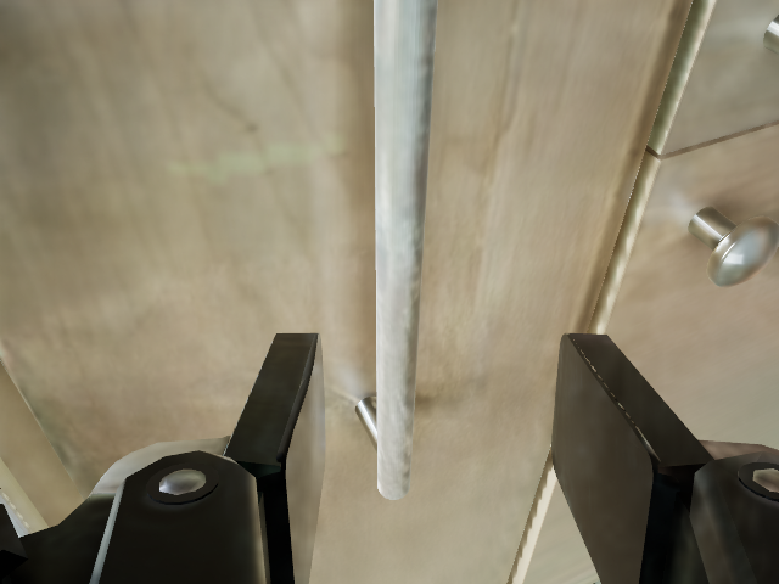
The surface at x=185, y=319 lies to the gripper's left.
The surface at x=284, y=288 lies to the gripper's left.
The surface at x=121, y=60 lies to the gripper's left.
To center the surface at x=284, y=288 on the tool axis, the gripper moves 0.037 metres left and 0.012 metres down.
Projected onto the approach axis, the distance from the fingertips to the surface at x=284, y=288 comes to 0.092 metres.
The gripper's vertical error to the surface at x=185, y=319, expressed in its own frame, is 0.018 metres down.
